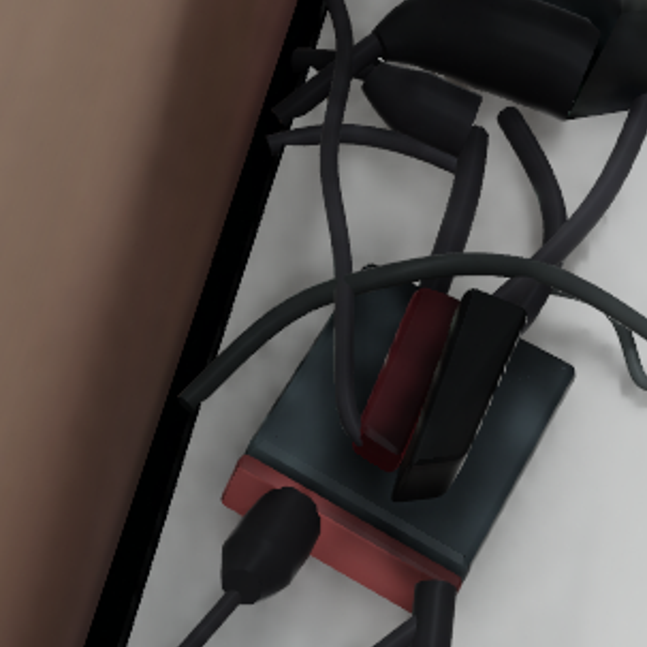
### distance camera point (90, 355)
It's 93.6 centimeters away.

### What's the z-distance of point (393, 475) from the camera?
Maybe 92.8 centimeters.

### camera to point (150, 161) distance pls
97.6 centimeters, roughly.

